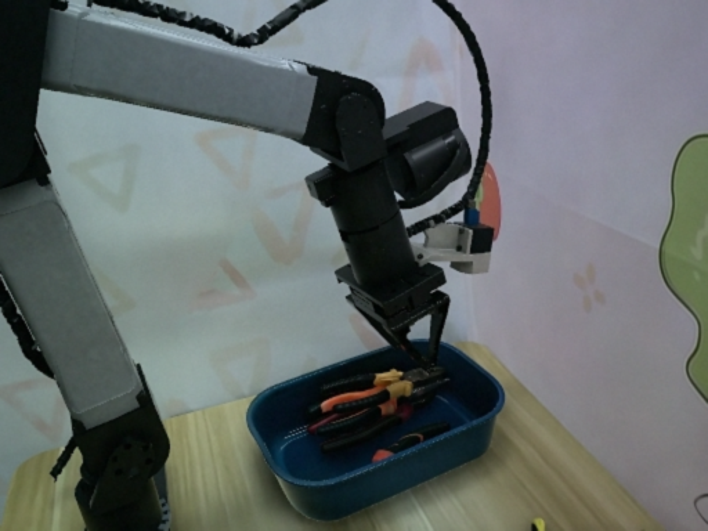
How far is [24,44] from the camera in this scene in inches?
14.79

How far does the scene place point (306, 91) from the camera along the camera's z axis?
1.550 ft

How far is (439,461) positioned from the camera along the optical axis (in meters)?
0.605

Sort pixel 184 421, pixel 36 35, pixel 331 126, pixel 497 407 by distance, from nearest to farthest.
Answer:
pixel 36 35 < pixel 331 126 < pixel 497 407 < pixel 184 421

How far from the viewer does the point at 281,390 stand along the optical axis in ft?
2.242

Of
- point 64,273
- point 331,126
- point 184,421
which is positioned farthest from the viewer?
point 184,421

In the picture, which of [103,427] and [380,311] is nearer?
[103,427]

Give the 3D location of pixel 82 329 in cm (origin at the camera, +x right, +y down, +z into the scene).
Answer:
(-19.7, 4.7, 47.3)

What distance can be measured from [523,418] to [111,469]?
414 mm

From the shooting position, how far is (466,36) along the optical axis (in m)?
0.572

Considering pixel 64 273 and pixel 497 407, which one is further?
pixel 497 407

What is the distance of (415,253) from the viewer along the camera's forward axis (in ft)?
1.945

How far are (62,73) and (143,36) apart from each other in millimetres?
56

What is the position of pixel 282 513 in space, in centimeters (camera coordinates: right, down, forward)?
(-6.6, 23.0, 60.4)

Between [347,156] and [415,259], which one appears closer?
[347,156]

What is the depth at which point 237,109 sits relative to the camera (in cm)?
46.3

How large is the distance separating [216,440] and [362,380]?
0.563ft

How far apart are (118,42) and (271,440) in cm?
42.5

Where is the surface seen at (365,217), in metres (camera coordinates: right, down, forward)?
(0.010, -0.040, 0.540)

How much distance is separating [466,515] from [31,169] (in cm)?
45.1

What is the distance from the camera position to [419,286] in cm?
55.3

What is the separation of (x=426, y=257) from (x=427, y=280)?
0.031 meters

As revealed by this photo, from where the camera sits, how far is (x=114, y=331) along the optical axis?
0.492 metres
